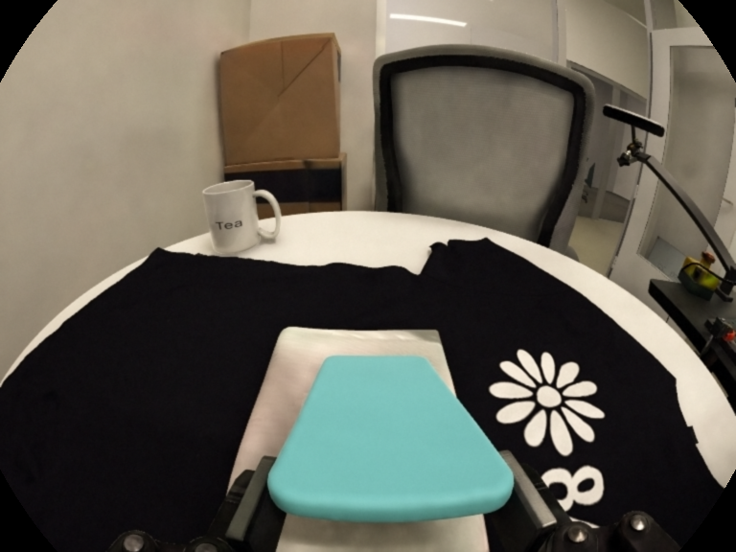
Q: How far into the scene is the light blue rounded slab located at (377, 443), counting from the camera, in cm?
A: 8.3 centimeters
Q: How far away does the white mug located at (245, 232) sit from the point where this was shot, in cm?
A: 39.5 centimeters
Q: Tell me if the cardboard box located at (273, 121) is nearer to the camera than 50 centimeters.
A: no
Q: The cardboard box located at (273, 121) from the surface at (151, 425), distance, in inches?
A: 47.8 inches
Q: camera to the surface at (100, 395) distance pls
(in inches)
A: 6.2 inches
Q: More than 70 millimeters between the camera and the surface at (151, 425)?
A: yes
